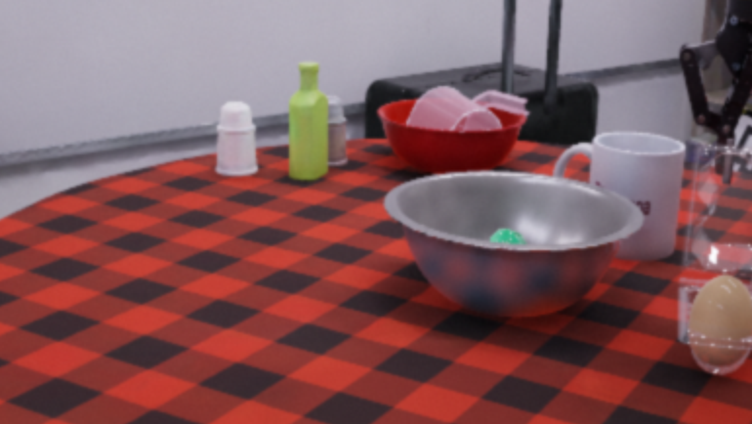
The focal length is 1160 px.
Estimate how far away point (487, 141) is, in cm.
122.3
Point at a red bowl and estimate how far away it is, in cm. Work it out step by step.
Pixel: (461, 153)
Opposite edges: (385, 132), (513, 145)
Size in pixels = √((513 - 385)² + (145 - 132)²) = 129 px
Physical size ≈ 13.9 cm
Depth = focal length · physical size / size in pixels = 1160 · 13.9 / 129 = 125.0 cm
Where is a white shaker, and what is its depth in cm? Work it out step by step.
Pixel: (231, 151)
Opposite edges: (237, 101), (237, 175)
Size in pixels = 175 - 101 = 74 px
Physical size ≈ 7.6 cm
Depth = focal length · physical size / size in pixels = 1160 · 7.6 / 74 = 119.1 cm
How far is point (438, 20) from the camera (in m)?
2.44
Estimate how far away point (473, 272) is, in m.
0.83
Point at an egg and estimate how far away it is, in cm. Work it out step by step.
Pixel: (715, 309)
Opposite edges: (722, 275), (722, 338)
Size in pixels = 338 - 275 = 63 px
Physical size ≈ 4.3 cm
Depth = focal length · physical size / size in pixels = 1160 · 4.3 / 63 = 79.2 cm
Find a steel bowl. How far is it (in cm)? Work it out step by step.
Pixel: (557, 276)
Opposite edges: (408, 244), (620, 244)
Size in pixels = 620 - 408 = 212 px
Physical size ≈ 15.7 cm
Depth = focal length · physical size / size in pixels = 1160 · 15.7 / 212 = 85.9 cm
